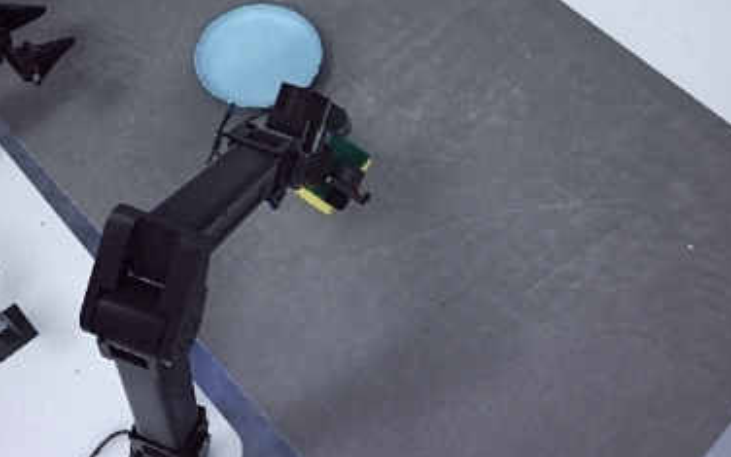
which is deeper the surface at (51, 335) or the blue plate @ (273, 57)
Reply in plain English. The farther one is the blue plate @ (273, 57).
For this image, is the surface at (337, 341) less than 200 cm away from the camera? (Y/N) Y
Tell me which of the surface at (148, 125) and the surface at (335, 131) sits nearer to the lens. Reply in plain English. The surface at (335, 131).
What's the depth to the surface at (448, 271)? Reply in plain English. Depth: 110.5 cm.
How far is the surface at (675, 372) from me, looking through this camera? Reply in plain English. Somewhere near 104.2 cm.
